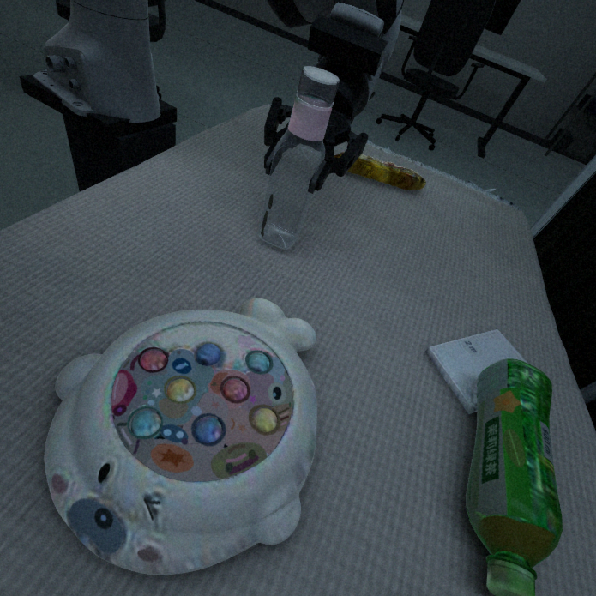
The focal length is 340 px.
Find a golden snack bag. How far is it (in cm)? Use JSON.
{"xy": [406, 182], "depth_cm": 74.8}
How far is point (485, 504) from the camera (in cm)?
28.5
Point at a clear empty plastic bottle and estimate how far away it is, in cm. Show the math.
Position in the image: (291, 195)
Endpoints: (270, 244), (314, 106)
Size in pixels = sqrt((314 - 270)^2 + (244 - 106)^2) = 145 px
Real size ≈ 17.7 cm
Depth = focal length * real size / size in pixels = 340 * 17.7 / 145 = 41.5 cm
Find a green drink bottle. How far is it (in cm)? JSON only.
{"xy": [507, 527], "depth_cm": 26.7}
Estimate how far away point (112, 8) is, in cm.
50.0
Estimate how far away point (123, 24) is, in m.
0.518
